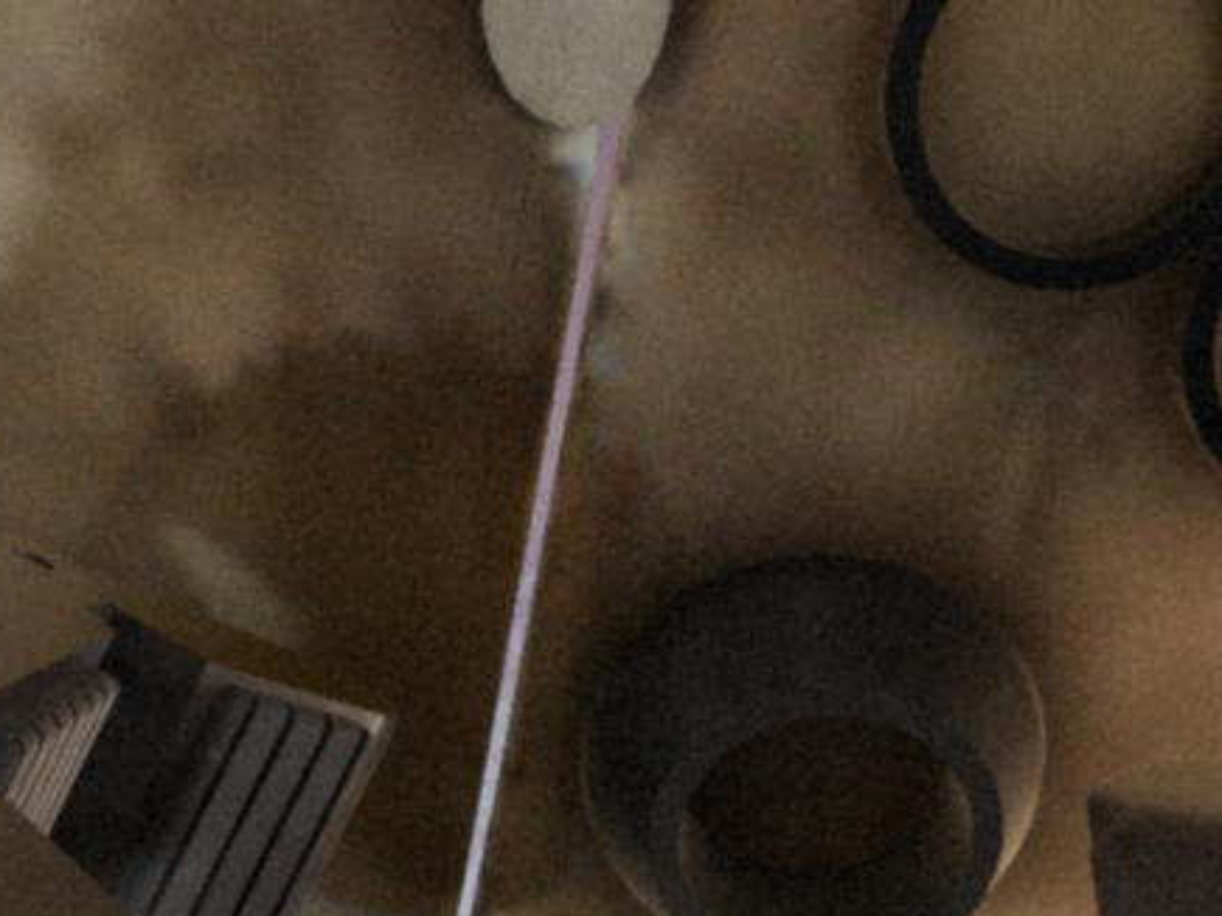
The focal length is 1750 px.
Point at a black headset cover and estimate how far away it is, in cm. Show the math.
Location: (745, 675)
Endpoints: (635, 632), (992, 884)
Span in the image = sqrt((992 - 635)^2 + (884 - 632)^2) = 437 px
Real span: about 4.4 cm
Distance = focal length * real span / span in the image = 1750 * 4.4 / 437 = 17.6 cm
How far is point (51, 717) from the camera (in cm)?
9.5
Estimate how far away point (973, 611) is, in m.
0.176
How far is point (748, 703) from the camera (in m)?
0.166
